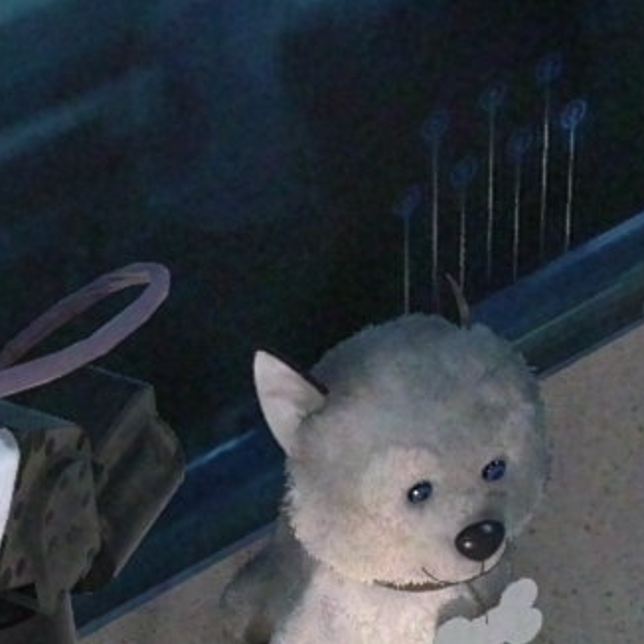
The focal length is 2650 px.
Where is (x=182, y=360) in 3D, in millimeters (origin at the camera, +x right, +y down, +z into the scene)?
(-68, 19, 1282)

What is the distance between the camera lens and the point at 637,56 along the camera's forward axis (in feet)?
4.52

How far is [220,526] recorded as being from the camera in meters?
1.38

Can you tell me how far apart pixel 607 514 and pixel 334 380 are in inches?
10.79

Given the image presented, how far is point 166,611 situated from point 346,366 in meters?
0.24

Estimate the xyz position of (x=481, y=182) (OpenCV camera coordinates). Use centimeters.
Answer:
(8.1, -7.1, 135.2)

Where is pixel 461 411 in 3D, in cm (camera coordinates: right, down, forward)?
(5.5, 3.5, 103.7)

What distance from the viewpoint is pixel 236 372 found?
1.31 metres

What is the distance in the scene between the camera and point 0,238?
1.16 meters

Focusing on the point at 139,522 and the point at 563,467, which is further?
the point at 563,467

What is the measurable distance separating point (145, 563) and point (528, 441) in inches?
13.67

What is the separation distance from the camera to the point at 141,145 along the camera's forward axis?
1.18 m

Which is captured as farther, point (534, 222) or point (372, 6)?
point (534, 222)

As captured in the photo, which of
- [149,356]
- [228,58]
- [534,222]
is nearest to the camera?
[228,58]

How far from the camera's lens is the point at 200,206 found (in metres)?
1.23

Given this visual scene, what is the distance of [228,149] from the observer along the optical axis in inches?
47.98

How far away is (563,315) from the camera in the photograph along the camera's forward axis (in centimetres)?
146.7

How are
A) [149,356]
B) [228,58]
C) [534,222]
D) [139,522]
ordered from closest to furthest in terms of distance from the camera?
[139,522]
[228,58]
[149,356]
[534,222]

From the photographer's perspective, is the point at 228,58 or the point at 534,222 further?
the point at 534,222

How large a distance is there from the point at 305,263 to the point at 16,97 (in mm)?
228

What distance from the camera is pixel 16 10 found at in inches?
42.99

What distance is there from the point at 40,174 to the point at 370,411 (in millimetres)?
209

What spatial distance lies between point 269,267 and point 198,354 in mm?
55
